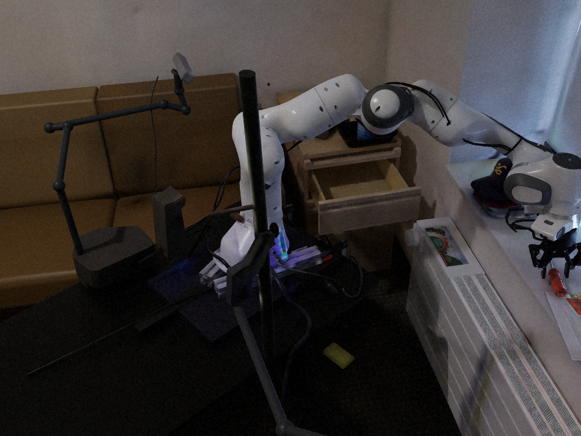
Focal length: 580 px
how far away is the red screwdriver at (562, 291) from the camera in this shot
Answer in m.
Approximately 1.52 m.
Camera-to-yellow sponge at (334, 354) range? Answer in m.
Estimated at 2.36 m.
Guess how far point (516, 200) is from the lens. Answer in m.
Roughly 1.41 m.
closer to camera: point (277, 415) or point (422, 30)?
Point (277, 415) is nearer.
Does point (261, 74) appear closer to the camera than point (45, 396) in this picture? Return a boolean.
False
How far is point (164, 48) from where the picture was taken? Answer in m.
Point (164, 48) sits about 2.45 m away.
